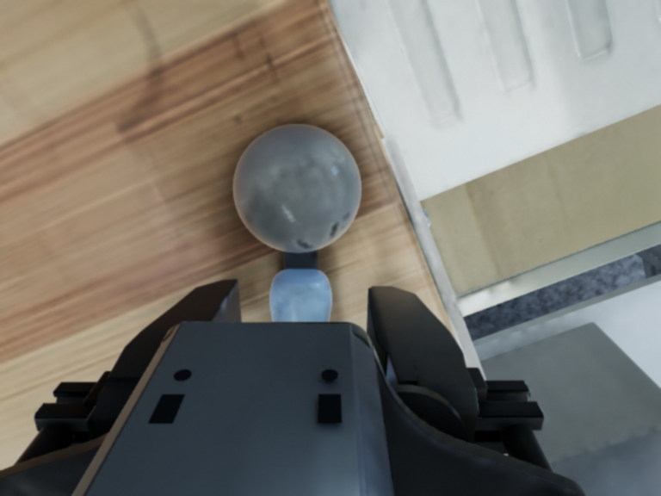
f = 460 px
How far from the camera would you say pixel x=639, y=313 is? Write numbers in words. Five hundred thirty-nine millimetres.
What's the distance from my viewpoint to pixel x=297, y=249? Write numbers in words. One hundred twenty-seven millimetres.
Camera-to-pixel x=649, y=295 range? Write numbers in words. Five hundred thirty millimetres.
Which sits further from the lens, pixel x=561, y=403 or pixel x=484, y=484? Pixel x=561, y=403.
depth of pixel x=405, y=492
Write numbers in words. Seventy-three millimetres.
Estimate the distance from the camera to pixel x=412, y=350. Write numbers in words. Ninety-five millimetres.
